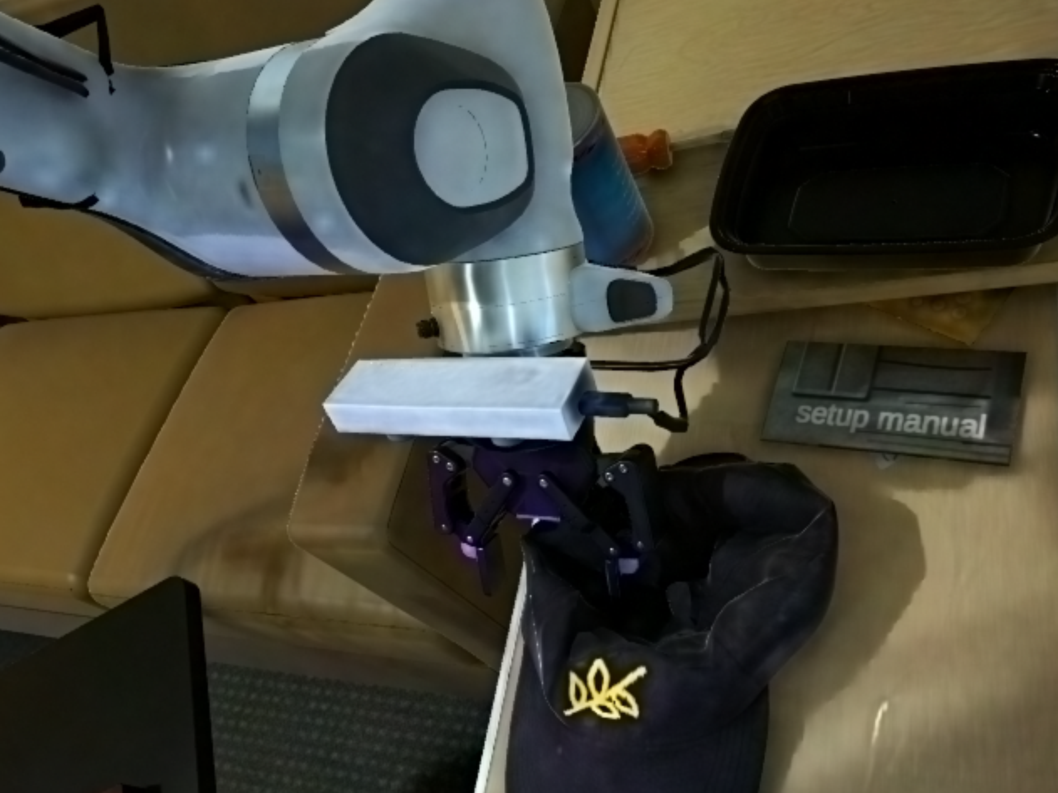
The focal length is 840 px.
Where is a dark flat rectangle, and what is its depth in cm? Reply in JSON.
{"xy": [924, 403], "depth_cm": 52.9}
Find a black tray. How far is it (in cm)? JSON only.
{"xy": [847, 205], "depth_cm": 57.4}
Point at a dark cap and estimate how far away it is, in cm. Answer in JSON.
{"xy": [710, 616], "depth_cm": 50.7}
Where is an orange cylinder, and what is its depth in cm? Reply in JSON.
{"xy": [639, 156], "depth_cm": 64.2}
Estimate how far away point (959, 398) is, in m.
0.522
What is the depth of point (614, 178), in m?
0.568
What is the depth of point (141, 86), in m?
0.355
